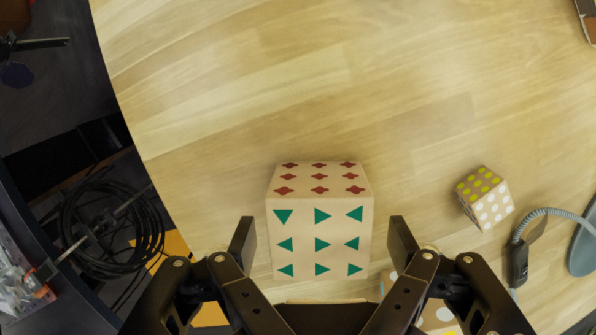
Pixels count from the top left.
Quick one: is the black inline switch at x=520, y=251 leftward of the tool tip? Nope.
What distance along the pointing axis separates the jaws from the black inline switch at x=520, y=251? 1.0 centimeters or so.
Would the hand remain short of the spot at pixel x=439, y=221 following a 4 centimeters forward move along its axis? Nope.
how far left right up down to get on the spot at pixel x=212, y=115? 7.0 centimeters left and 6.1 centimeters up in the end effector's frame.
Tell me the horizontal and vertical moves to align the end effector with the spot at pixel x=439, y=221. Slide 9.0 centimeters right and 2.0 centimeters down.
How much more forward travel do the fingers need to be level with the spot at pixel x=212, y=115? The spot at pixel x=212, y=115: 2.5 centimeters.
